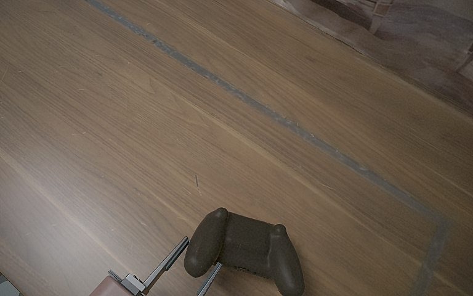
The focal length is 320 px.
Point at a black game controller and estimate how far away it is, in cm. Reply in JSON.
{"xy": [208, 248], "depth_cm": 38.8}
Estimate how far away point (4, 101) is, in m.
0.58
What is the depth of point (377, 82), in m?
0.68
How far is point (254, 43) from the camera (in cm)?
69.9
